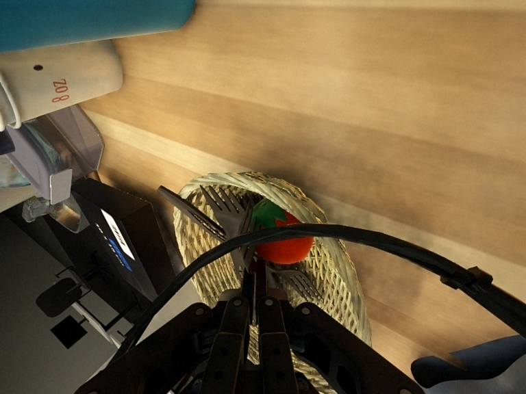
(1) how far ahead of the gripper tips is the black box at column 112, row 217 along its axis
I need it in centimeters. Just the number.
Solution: 9.9
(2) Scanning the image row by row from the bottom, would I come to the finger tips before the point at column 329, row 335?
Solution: no
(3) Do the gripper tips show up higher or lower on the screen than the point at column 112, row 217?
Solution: lower
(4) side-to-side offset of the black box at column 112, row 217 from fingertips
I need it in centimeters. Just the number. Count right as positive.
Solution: -16.1
